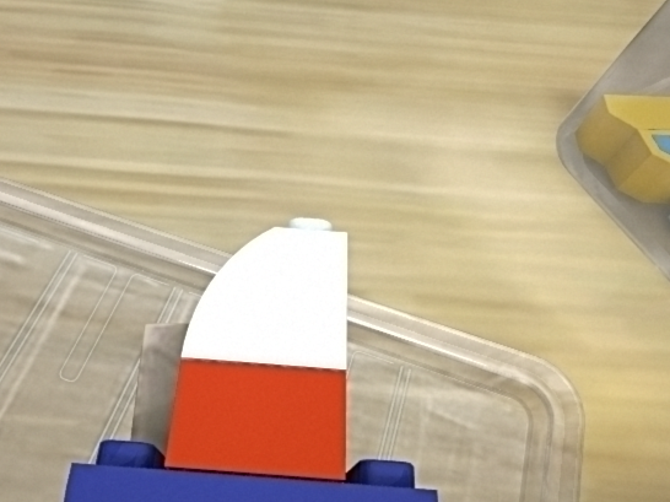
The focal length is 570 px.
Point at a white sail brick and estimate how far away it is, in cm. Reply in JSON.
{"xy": [277, 303], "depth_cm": 11.5}
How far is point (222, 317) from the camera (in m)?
0.113
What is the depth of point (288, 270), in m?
0.119
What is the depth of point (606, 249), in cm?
28.4
